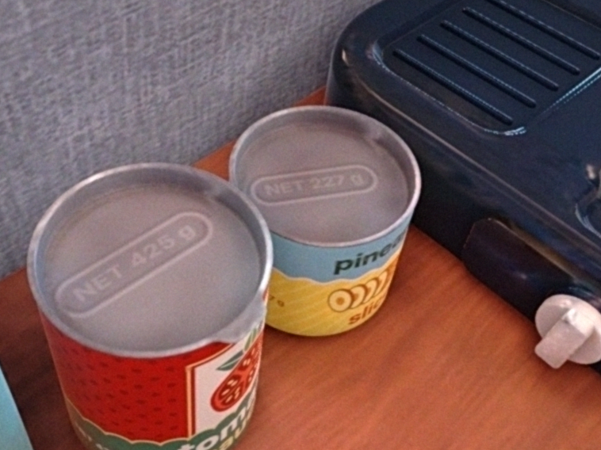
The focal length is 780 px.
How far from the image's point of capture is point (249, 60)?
339 mm

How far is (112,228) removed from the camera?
0.221 meters

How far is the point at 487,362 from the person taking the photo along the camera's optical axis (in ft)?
0.960

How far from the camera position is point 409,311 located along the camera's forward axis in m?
0.303

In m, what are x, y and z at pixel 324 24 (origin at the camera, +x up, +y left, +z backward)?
(0.093, -0.011, -0.365)

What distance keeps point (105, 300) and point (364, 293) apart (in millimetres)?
103

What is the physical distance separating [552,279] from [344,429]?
0.090 meters

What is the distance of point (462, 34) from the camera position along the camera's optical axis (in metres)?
0.347

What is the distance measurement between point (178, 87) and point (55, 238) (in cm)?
11.7

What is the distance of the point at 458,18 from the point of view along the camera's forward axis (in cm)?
35.7

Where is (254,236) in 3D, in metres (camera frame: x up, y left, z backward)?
(-0.003, 0.013, -0.223)

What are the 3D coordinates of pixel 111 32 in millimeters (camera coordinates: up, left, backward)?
(67, 66, -269)

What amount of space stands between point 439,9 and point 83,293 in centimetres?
22.5

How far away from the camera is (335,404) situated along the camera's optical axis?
27.5cm

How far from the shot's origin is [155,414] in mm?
213

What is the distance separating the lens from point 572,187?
29.1 centimetres

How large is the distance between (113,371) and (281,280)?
84 millimetres

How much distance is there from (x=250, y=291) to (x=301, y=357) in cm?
8.1
